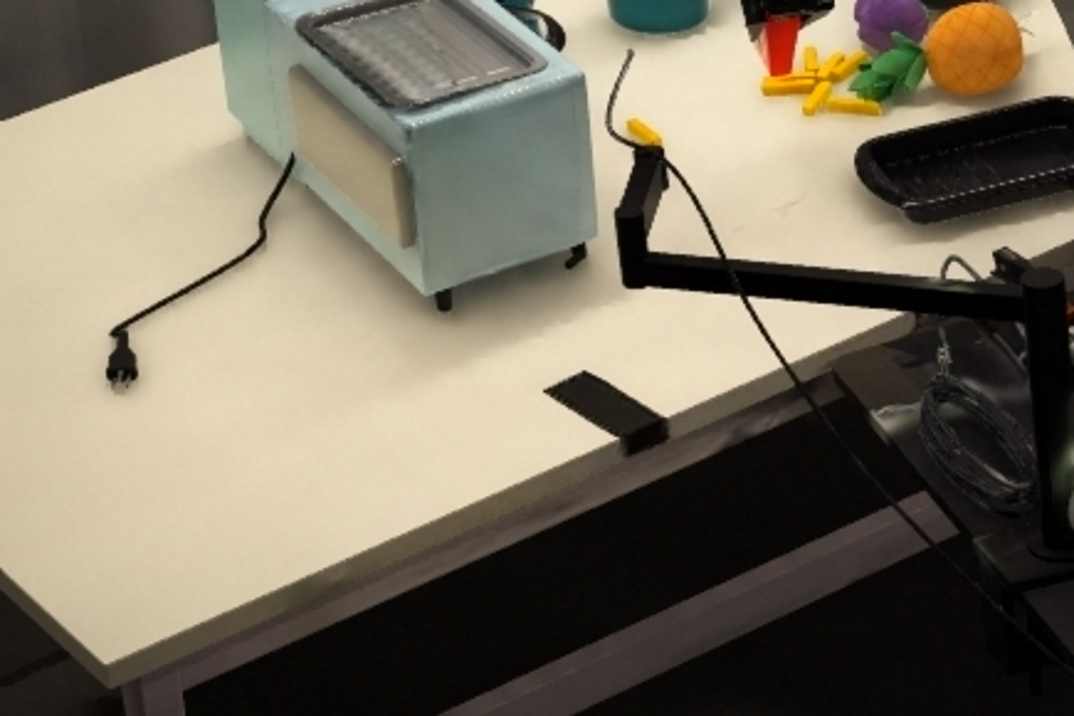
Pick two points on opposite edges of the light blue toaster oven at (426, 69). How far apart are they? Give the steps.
Physical size ~ 25.6 cm
Edge pixels: (314, 192), (491, 0)
Size in the image = sqrt((491 - 314)**2 + (192 - 0)**2) = 261 px
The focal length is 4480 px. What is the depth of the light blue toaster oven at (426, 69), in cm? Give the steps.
Distance from the camera = focal length * physical size / size in the image = 4480 * 25.6 / 261 = 439.4 cm
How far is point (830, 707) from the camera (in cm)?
487.0
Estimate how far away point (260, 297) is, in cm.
417.2
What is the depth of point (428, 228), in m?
4.065
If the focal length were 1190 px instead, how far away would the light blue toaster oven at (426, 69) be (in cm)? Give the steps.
Distance from the camera = focal length * physical size / size in the image = 1190 * 25.6 / 261 = 116.7 cm
